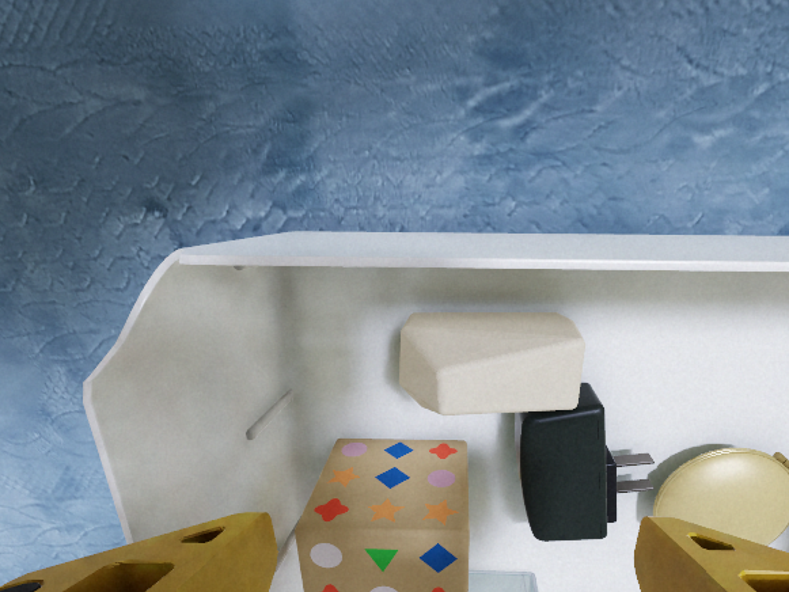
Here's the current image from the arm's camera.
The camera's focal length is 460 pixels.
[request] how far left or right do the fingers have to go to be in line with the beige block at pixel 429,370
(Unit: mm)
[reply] 7mm to the left
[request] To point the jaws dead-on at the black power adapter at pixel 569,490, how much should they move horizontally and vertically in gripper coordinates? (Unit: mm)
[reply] 45mm to the right and 50mm down
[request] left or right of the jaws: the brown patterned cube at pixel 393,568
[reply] Left
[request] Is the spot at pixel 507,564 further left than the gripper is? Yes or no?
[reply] No
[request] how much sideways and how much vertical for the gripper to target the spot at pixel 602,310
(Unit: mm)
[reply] 56mm to the right and 13mm up
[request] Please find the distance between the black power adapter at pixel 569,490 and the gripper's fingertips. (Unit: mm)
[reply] 96mm
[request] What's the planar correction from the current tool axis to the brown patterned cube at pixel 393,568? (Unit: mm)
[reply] 19mm to the left and 54mm down
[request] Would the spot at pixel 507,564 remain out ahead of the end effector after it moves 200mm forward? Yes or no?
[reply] No
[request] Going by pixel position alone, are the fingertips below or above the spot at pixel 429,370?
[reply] Below
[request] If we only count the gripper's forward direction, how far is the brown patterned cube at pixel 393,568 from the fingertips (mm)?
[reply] 36mm
